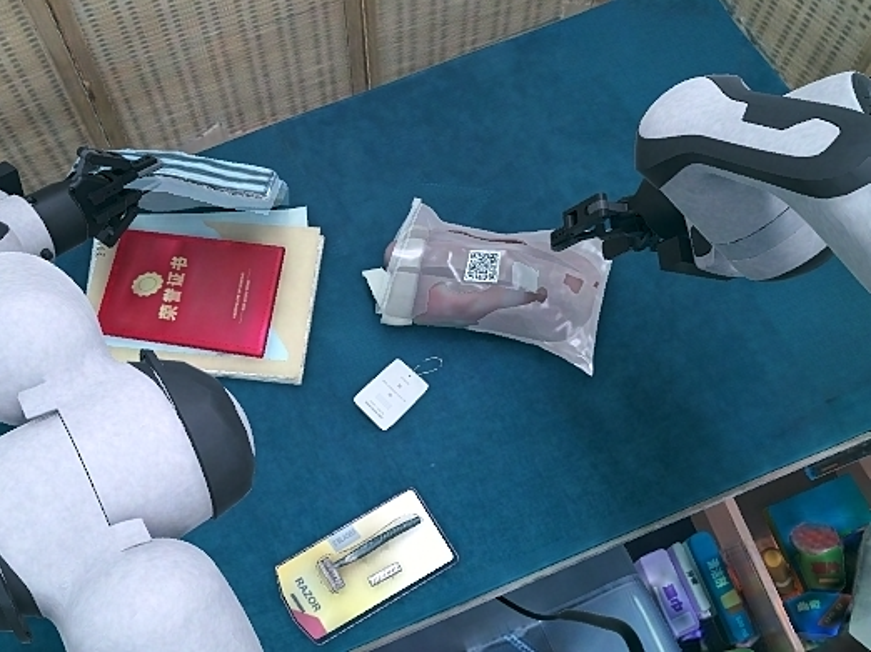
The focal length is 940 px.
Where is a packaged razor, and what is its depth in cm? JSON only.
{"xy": [371, 557], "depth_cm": 107.0}
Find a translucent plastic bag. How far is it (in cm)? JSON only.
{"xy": [528, 270], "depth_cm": 112.4}
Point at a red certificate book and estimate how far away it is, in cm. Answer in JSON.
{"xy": [181, 300], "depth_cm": 121.2}
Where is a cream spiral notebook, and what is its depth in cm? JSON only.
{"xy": [309, 240], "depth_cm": 124.4}
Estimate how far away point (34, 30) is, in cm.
146.2
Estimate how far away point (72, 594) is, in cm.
53.2
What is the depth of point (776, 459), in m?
1.093
